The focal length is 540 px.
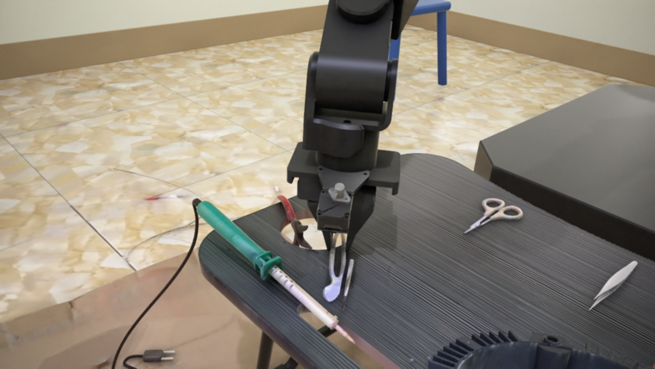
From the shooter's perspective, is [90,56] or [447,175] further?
[90,56]

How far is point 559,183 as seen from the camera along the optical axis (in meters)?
0.709

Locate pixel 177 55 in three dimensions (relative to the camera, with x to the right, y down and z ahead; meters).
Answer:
(-0.572, -0.494, 2.050)

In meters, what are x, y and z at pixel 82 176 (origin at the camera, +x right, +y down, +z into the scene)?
(-0.541, -0.019, 1.186)

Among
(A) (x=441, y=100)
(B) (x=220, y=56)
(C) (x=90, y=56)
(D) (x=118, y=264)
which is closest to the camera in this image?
(D) (x=118, y=264)

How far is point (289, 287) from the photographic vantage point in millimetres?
481

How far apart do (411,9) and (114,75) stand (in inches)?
59.55

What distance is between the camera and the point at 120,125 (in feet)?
4.715

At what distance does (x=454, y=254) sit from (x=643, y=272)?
0.190 metres

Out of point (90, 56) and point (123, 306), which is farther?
point (90, 56)

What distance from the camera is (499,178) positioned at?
746 mm

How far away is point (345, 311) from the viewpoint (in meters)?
0.473

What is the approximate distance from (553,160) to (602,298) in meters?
0.313

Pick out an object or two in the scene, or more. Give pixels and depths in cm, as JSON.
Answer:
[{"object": "small cream handled scissors", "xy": [488, 213], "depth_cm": 62.2}, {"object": "red handled pliers", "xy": [300, 230], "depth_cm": 56.6}, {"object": "green handled soldering iron", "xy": [240, 239], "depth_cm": 51.5}, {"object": "silver metal tweezers", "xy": [606, 290], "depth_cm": 49.6}, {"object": "black cord", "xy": [186, 257], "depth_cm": 61.7}]

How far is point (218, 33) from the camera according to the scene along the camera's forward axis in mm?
2177

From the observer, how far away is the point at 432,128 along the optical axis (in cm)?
152.5

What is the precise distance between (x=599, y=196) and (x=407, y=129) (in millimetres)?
852

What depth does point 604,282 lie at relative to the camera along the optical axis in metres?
0.527
